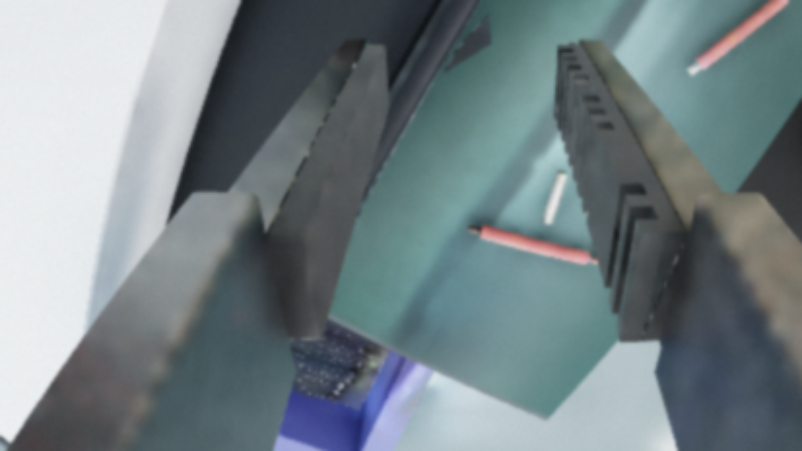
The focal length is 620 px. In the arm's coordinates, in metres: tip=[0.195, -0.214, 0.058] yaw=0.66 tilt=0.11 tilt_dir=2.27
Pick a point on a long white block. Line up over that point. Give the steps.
Long white block: pixel (22, 243)
Going straight down, the gripper lands at: (473, 1)
Offset right in the picture ≈ -0.124 m
Offset up in the picture ≈ -0.048 m
Picture right, in the arm's axes = (cos(yaw), sin(yaw)) = (cos(0.66), sin(0.66)) = (0.790, 0.613)
Picture up, in the arm's axes = (-sin(yaw), cos(yaw)) = (-0.613, 0.790)
Move = offset right * picture right + offset up * picture up = -0.124 * (0.790, 0.613) + (-0.048) * (-0.613, 0.790) = (-0.069, -0.114) m
New position = tip + move = (0.195, -0.214) + (-0.069, -0.114) = (0.126, -0.328) m
Distance to move = sqrt((-0.069)^2 + (-0.114)^2) = 0.133 m
Already lined up (within 0.02 m)? 0.133 >= 0.02, so no
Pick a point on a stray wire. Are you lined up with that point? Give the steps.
Stray wire: pixel (521, 242)
Going straight down, the gripper lands at: (473, 1)
Offset right in the picture ≈ 0.018 m
Offset up in the picture ≈ -0.089 m
Picture right, in the arm's axes = (cos(yaw), sin(yaw)) = (cos(0.66), sin(0.66)) = (0.790, 0.613)
Picture up, in the arm's axes = (-sin(yaw), cos(yaw)) = (-0.613, 0.790)
Move = offset right * picture right + offset up * picture up = 0.018 * (0.790, 0.613) + (-0.089) * (-0.613, 0.790) = (0.069, -0.059) m
New position = tip + move = (0.195, -0.214) + (0.069, -0.059) = (0.264, -0.273) m
Distance to move = sqrt(0.069^2 + (-0.059)^2) = 0.091 m
Lined up (within 0.02 m)? 0.091 >= 0.02, so no
